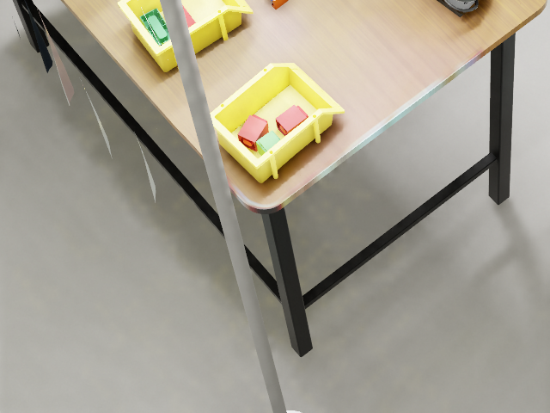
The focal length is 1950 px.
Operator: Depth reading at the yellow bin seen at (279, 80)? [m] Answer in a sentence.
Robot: Seen from the camera, the yellow bin seen at (279, 80) lies at a depth of 2.98 metres.
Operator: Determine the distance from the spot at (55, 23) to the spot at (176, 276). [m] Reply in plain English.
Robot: Straight-line distance, the spot at (55, 23) to the spot at (176, 276): 0.63 metres.
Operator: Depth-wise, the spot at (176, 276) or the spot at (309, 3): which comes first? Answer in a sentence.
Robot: Between the spot at (309, 3) and the spot at (176, 276), the nearer to the camera turns out to be the spot at (309, 3).
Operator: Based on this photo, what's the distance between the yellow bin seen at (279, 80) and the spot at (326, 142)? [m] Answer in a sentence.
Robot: The direct distance between the yellow bin seen at (279, 80) and the spot at (326, 142) works out to 0.12 metres.
